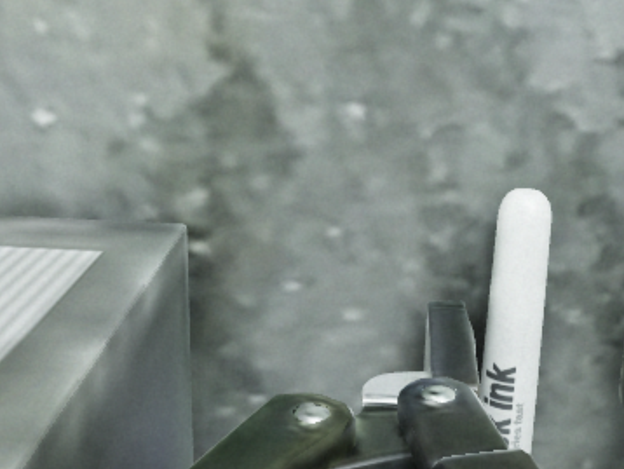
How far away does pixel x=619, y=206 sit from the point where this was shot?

16 cm.

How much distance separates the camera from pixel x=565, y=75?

15 cm.

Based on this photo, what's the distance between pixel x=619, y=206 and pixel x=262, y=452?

9 cm.

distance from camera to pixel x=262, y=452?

11 cm.

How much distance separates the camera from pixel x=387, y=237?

17 cm.

